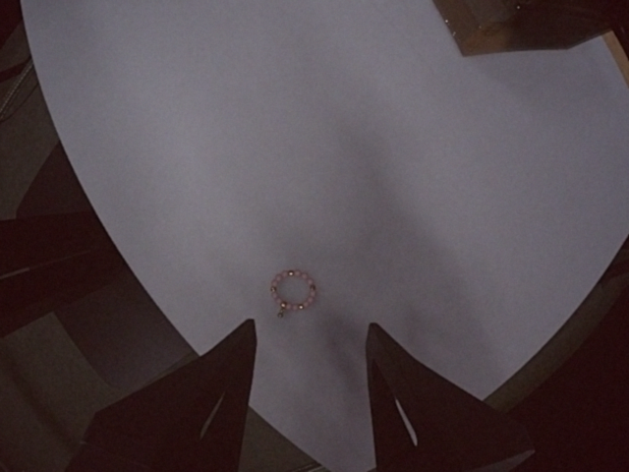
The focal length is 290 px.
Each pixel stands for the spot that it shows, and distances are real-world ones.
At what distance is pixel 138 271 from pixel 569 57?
0.393m

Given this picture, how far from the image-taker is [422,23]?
0.148 meters

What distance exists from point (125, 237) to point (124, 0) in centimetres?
19.1

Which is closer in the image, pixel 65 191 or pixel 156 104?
pixel 156 104

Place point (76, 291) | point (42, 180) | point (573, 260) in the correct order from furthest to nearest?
point (42, 180), point (76, 291), point (573, 260)

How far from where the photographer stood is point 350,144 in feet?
0.521

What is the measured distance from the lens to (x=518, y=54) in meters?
0.151

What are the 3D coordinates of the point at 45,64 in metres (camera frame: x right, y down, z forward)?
(-0.236, -0.151, 0.141)

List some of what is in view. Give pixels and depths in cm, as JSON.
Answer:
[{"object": "pink bead bracelet", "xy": [281, 302], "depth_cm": 16.6}]

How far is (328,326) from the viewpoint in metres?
0.172

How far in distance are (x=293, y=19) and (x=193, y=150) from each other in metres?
0.106

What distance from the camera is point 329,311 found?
6.74 inches

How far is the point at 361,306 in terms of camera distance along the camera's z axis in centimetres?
17.1

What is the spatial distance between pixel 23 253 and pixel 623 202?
0.783m

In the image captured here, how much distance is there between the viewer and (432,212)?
0.541 feet

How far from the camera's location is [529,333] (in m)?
0.179

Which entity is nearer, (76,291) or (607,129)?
(607,129)

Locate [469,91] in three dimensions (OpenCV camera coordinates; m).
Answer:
(0.102, -0.095, 0.155)
